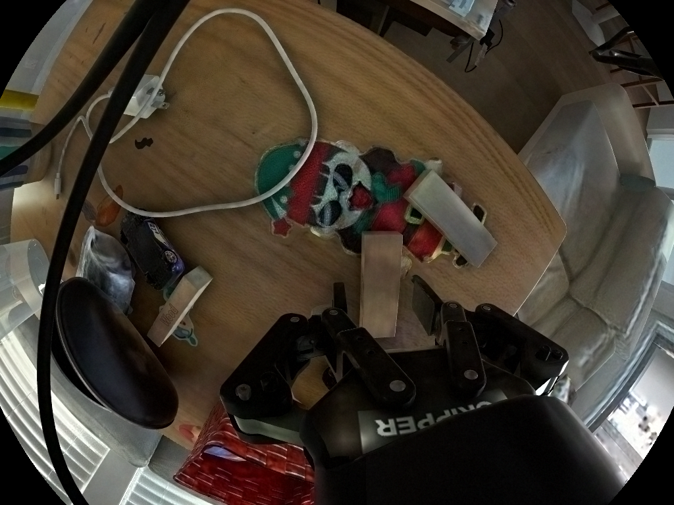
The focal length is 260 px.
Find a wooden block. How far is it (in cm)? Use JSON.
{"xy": [383, 302], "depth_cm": 17.0}
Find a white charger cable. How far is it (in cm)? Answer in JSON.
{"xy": [297, 168], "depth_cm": 15.2}
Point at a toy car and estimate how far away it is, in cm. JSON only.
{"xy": [139, 229], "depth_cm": 14.6}
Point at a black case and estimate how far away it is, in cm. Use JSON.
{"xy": [121, 375], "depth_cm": 12.3}
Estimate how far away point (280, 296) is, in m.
0.18
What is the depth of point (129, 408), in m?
0.12
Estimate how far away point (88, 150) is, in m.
0.03
